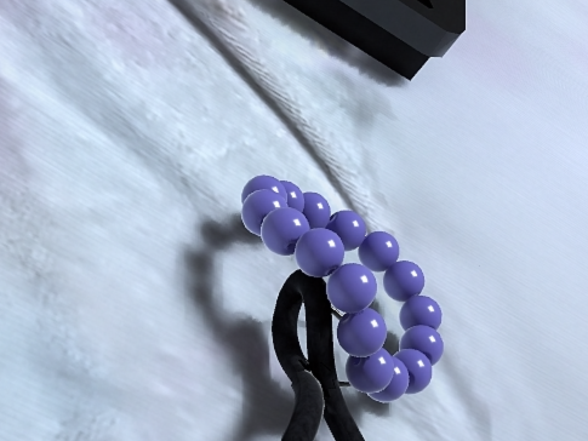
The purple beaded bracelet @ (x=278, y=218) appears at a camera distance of 19.7 cm.
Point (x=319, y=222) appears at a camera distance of 22.8 cm.
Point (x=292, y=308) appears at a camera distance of 20.5 cm.
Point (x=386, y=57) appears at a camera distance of 31.3 cm.
